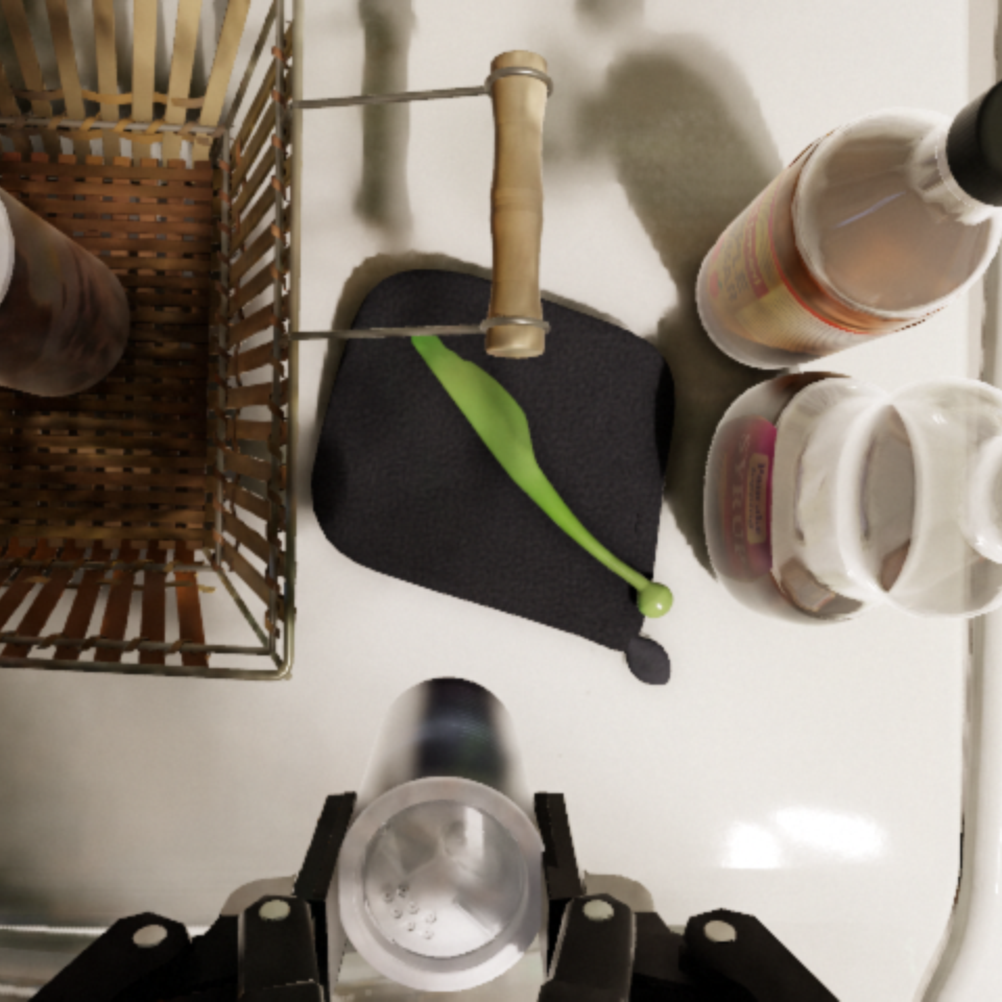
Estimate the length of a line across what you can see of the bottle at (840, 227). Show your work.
Actual span ≈ 6.7 cm
Endpoints: (808, 146), (884, 335)
Span in pixels = √((884 − 808)² + (335 − 146)²) = 204 px
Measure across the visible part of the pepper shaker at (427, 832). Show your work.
Actual span ≈ 3.7 cm
Endpoints: (346, 828), (542, 839)
Span in pixels = √((542 − 346)² + (839 − 828)²) = 196 px
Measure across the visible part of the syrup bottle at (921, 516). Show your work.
Actual span ≈ 6.6 cm
Endpoints: (920, 617), (923, 380)
Span in pixels = √((923 − 920)² + (617 − 380)²) = 237 px
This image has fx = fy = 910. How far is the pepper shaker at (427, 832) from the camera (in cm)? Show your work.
Depth = focal length × actual span / span in pixels = 910 × 3.7 / 196 = 17.2 cm
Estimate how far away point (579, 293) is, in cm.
40.5
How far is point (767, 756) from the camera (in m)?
0.407
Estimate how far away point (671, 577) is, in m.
0.406
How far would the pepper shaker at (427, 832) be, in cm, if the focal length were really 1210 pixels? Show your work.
Depth = focal length × actual span / span in pixels = 1210 × 3.7 / 196 = 22.8 cm
